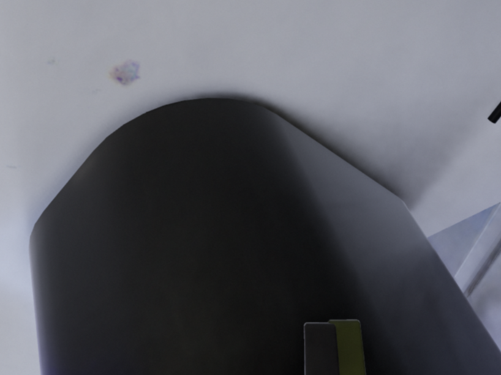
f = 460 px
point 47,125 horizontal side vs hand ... Left
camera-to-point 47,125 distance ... 0.187 m
